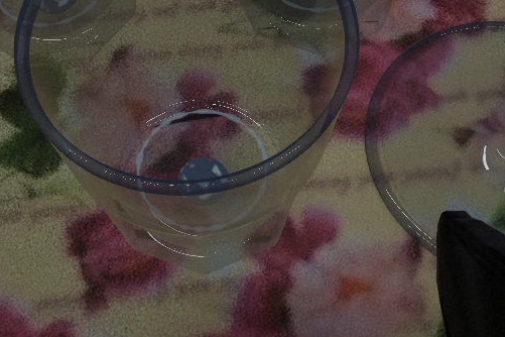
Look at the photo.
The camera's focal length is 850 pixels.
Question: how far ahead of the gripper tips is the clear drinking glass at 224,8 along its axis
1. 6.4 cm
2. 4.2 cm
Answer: 1. 6.4 cm

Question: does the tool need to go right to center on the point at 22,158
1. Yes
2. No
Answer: 2. No

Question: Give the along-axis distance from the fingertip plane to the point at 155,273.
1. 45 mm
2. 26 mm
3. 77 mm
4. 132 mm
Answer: 2. 26 mm

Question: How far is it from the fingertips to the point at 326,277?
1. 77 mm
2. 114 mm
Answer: 1. 77 mm

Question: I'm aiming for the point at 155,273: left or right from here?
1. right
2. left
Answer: 2. left

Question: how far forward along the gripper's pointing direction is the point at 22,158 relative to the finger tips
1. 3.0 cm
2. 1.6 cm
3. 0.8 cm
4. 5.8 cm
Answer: 4. 5.8 cm

